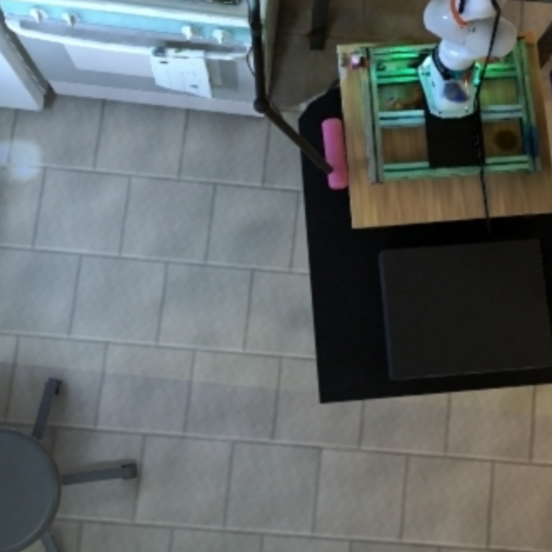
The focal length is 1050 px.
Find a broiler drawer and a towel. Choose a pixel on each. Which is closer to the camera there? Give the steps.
Broiler drawer: pixel (164, 99), depth ~ 371.6 cm
Towel: pixel (165, 65), depth ~ 317.0 cm
Compare the depths: 317.0 < 371.6
Closer to the camera: towel
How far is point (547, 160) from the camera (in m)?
3.155
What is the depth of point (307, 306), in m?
3.742
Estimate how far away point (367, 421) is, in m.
3.680
